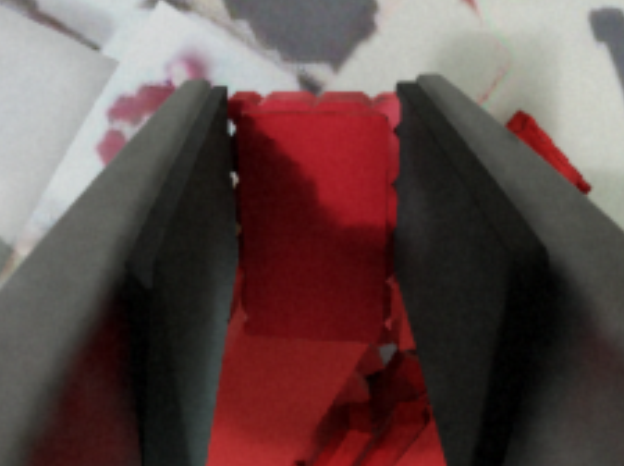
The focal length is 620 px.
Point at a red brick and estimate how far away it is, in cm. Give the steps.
Location: (306, 253)
Edge pixels: (236, 217), (396, 217)
Span in the image = 396 - 236 = 160 px
Actual span ≈ 2.3 cm
Depth = focal length × actual span / span in the image = 620 × 2.3 / 160 = 8.9 cm
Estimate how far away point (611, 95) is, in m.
0.15
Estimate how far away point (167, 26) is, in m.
0.13
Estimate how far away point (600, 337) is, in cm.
3.1
